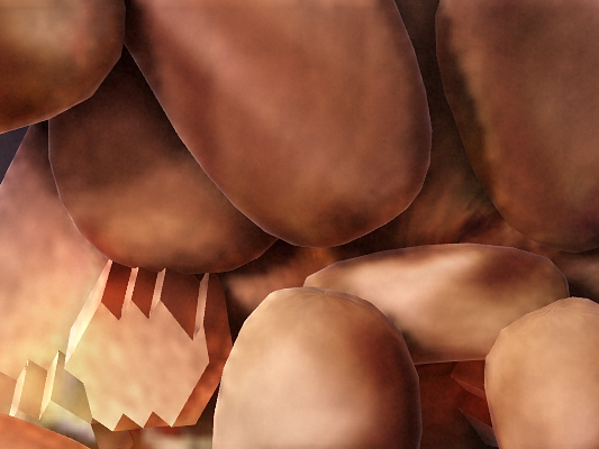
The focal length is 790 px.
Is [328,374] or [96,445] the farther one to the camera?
[96,445]

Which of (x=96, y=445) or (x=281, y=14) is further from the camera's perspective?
(x=96, y=445)

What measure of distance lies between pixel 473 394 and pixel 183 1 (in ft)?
0.27

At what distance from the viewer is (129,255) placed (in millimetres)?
133

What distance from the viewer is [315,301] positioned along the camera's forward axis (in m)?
0.11

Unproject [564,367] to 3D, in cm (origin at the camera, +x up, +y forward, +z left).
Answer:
(-2.0, 10.9, -3.6)

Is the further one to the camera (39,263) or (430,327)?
(39,263)

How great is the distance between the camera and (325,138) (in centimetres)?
11.2

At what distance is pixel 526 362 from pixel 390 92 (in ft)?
0.14

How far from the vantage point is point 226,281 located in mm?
141

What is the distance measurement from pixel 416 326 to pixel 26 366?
73 mm

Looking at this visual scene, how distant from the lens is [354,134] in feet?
0.37

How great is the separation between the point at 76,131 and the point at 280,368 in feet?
0.17

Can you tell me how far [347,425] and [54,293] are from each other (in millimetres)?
63

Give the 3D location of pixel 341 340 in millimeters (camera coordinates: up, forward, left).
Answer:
(-16, 109, -6)

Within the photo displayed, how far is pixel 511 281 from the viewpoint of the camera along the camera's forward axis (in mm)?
119

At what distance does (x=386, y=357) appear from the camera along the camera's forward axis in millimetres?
109

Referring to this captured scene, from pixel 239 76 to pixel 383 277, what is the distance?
0.121 feet

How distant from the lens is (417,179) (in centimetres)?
11.8

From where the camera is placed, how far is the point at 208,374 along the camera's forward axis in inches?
5.24

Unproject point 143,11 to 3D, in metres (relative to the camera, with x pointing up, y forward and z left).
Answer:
(0.030, 0.111, 0.022)
